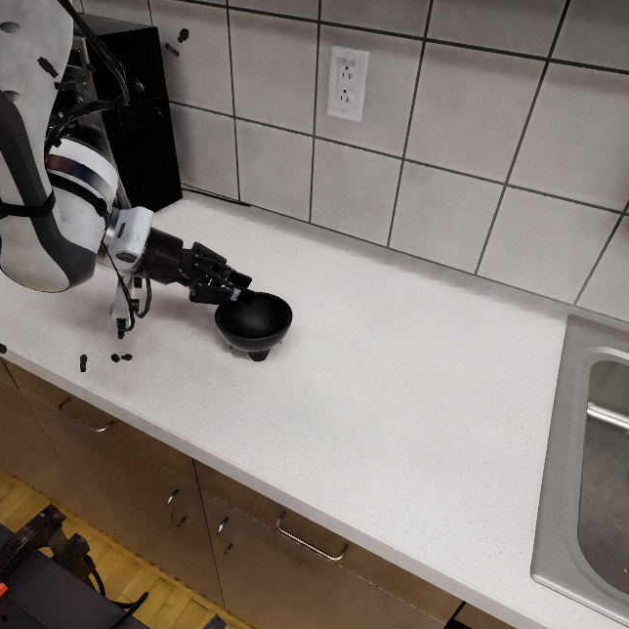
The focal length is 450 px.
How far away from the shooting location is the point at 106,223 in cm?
55.0

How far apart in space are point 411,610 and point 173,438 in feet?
1.41

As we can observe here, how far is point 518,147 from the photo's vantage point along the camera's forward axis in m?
0.80

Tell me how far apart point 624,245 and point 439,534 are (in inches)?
24.51

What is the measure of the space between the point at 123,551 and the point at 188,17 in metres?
1.38

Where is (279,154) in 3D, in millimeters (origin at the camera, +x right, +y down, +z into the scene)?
(-77, -357, 1037)

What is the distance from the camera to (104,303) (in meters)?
0.82

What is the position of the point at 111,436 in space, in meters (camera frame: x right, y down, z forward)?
(-0.360, 0.218, 0.814)

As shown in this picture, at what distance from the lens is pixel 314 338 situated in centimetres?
78.0

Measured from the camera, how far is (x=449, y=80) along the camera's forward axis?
79.2cm

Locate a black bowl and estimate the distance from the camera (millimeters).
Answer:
(266, 327), 774 millimeters

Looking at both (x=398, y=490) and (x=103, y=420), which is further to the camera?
(x=103, y=420)

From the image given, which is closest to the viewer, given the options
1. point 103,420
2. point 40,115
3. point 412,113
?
point 40,115

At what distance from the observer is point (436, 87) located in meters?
0.81

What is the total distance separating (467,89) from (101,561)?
1484 millimetres

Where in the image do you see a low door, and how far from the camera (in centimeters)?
(278, 573), 81.0 centimeters

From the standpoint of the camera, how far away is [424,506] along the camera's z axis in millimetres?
547

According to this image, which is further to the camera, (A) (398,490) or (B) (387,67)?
(B) (387,67)

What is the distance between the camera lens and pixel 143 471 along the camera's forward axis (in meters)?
0.84
